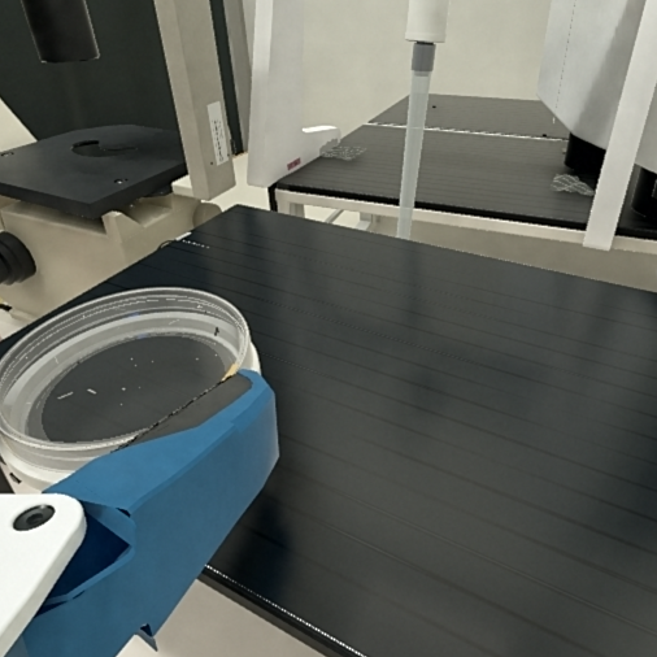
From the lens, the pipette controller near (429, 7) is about 29.8 centimetres away.
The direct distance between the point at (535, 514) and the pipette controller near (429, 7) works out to 28.9 centimetres.
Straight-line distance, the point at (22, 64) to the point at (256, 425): 78.8 centimetres.
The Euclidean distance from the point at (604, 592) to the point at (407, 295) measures 16.8 centimetres.
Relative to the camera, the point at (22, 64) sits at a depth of 70.2 centimetres.
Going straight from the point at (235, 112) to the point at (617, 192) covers 85.1 centimetres.
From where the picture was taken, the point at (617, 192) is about 30.1 centimetres away.
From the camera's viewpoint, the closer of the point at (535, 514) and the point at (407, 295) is the point at (535, 514).
